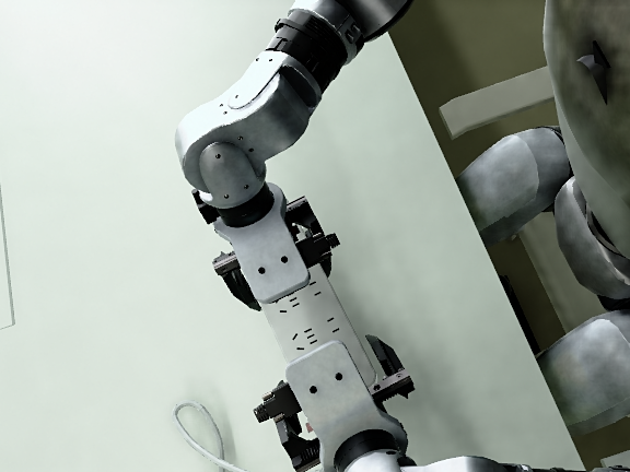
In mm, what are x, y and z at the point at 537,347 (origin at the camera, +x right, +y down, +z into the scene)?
(445, 224, 1279)

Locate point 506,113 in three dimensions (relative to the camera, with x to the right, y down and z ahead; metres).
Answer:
(0.255, -0.163, 0.848)

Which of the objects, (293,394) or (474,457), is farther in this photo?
(293,394)

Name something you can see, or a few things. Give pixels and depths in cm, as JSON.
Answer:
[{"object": "white cord", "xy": [221, 464], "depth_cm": 59.1}]

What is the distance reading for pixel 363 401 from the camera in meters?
0.449

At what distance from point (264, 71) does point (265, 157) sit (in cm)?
6.6

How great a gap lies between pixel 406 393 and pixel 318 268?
15.4 cm

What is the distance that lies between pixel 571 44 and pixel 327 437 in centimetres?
30.3

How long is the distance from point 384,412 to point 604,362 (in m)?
0.283

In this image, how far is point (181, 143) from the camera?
0.494m

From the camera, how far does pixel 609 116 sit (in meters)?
0.357

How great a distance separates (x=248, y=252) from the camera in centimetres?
51.5

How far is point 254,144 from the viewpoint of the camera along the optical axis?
0.491 meters

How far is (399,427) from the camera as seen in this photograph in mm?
469

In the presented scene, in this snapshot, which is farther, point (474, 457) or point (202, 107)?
point (202, 107)

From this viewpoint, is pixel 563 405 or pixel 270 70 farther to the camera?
pixel 563 405

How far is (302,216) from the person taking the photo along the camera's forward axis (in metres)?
0.585

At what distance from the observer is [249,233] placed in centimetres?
52.7
